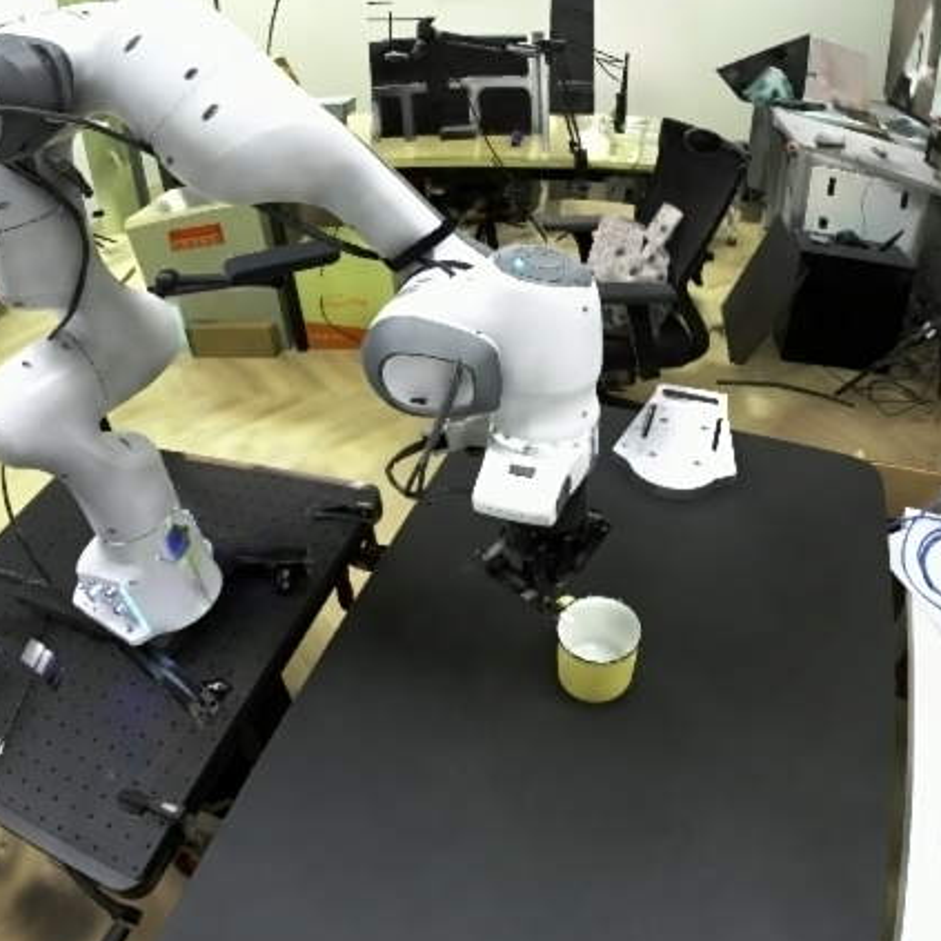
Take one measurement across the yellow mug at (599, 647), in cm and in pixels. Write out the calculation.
Physical size ≈ 11.9 cm
Opposite edges: (599, 596), (599, 702)
Size in the image = 702 - 596 = 106 px
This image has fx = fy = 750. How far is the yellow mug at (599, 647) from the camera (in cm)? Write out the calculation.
Depth = focal length * physical size / size in the image = 750 * 11.9 / 106 = 84.2 cm
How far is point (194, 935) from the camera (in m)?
0.65
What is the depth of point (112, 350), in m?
0.66
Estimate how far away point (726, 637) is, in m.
0.89
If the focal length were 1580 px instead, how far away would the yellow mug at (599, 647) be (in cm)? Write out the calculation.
Depth = focal length * physical size / size in the image = 1580 * 11.9 / 106 = 177.4 cm
